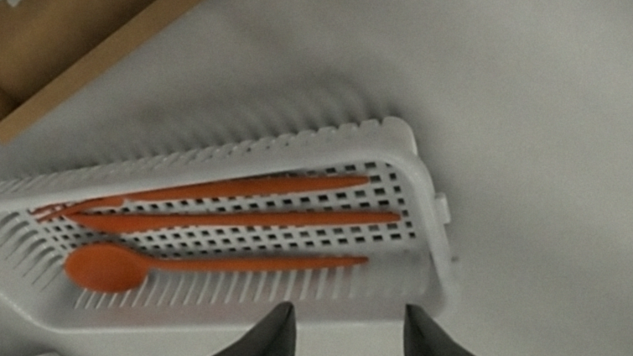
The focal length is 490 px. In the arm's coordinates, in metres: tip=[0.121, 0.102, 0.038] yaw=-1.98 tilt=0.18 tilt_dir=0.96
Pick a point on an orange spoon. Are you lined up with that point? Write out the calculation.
Orange spoon: at (85, 260)
Spot straight below the gripper: (392, 130)
Offset right in the picture ≈ -0.176 m
Offset up in the picture ≈ -0.110 m
Picture right, in the arm's axes = (cos(yaw), sin(yaw)) = (cos(-1.98), sin(-1.98)) = (-0.398, -0.917)
Picture up, in the arm's axes = (-sin(yaw), cos(yaw)) = (0.917, -0.398)
Move = offset right × picture right + offset up × picture up = -0.176 × (-0.398, -0.917) + (-0.110) × (0.917, -0.398) = (-0.031, 0.205) m
New position = tip + move = (0.121, 0.102) + (-0.031, 0.205) = (0.090, 0.307) m
Length of the move = √((-0.031)² + 0.205²) = 0.207 m
Lined up (within 0.02 m)? 0.207 ≥ 0.02, so no
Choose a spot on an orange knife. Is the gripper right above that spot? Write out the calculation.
Orange knife: at (140, 220)
Spot straight below the gripper: (392, 130)
Offset right in the picture ≈ -0.134 m
Offset up in the picture ≈ -0.076 m
Picture right, in the arm's axes = (cos(yaw), sin(yaw)) = (cos(-1.98), sin(-1.98)) = (-0.398, -0.917)
Picture up, in the arm's axes = (-sin(yaw), cos(yaw)) = (0.917, -0.398)
Move = offset right × picture right + offset up × picture up = -0.134 × (-0.398, -0.917) + (-0.076) × (0.917, -0.398) = (-0.016, 0.153) m
New position = tip + move = (0.121, 0.102) + (-0.016, 0.153) = (0.105, 0.255) m
Length of the move = √((-0.016)² + 0.153²) = 0.154 m
Lined up (within 0.02 m)? 0.154 ≥ 0.02, so no
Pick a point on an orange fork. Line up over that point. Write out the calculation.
Orange fork: at (259, 184)
Spot straight below the gripper: (392, 130)
Offset right in the picture ≈ -0.060 m
Offset up in the picture ≈ -0.035 m
Picture right, in the arm's axes = (cos(yaw), sin(yaw)) = (cos(-1.98), sin(-1.98)) = (-0.398, -0.917)
Picture up, in the arm's axes = (-sin(yaw), cos(yaw)) = (0.917, -0.398)
Move = offset right × picture right + offset up × picture up = -0.060 × (-0.398, -0.917) + (-0.035) × (0.917, -0.398) = (-0.008, 0.069) m
New position = tip + move = (0.121, 0.102) + (-0.008, 0.069) = (0.113, 0.171) m
Length of the move = √((-0.008)² + 0.069²) = 0.069 m
Lined up before moving (within 0.02 m)? 0.069 ≥ 0.02, so no
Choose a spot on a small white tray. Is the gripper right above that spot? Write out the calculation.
Small white tray: at (38, 307)
Spot straight below the gripper: (392, 130)
Offset right in the picture ≈ -0.209 m
Offset up in the picture ≈ -0.143 m
Picture right, in the arm's axes = (cos(yaw), sin(yaw)) = (cos(-1.98), sin(-1.98)) = (-0.398, -0.917)
Picture up, in the arm's axes = (-sin(yaw), cos(yaw)) = (0.917, -0.398)
Move = offset right × picture right + offset up × picture up = -0.209 × (-0.398, -0.917) + (-0.143) × (0.917, -0.398) = (-0.048, 0.249) m
New position = tip + move = (0.121, 0.102) + (-0.048, 0.249) = (0.073, 0.351) m
Length of the move = √((-0.048)² + 0.249²) = 0.254 m
Lined up (within 0.02 m)? 0.254 ≥ 0.02, so no
